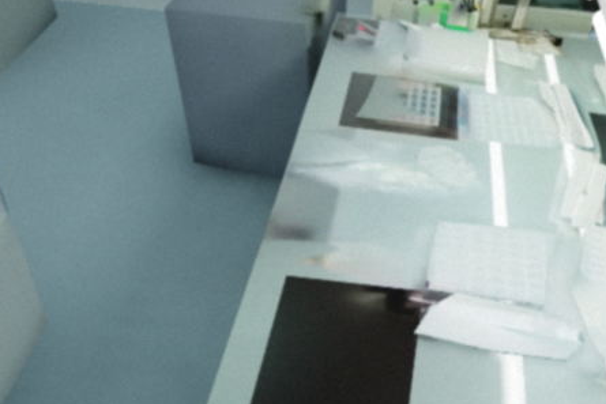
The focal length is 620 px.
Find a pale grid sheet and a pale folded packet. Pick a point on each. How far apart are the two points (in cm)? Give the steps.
Pale grid sheet: at (527, 116), depth ≈ 189.9 cm
Pale folded packet: at (450, 316), depth ≈ 132.8 cm
Offset in the image plane ≈ 66.5 cm
Depth offset = 189.9 − 132.8 = 57.1 cm
Distance = √(offset in the image plane² + depth offset²) = √(66.5² + 57.1²) = 87.7 cm
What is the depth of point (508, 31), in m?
2.287
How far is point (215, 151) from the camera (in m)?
2.852
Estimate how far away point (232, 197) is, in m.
2.766
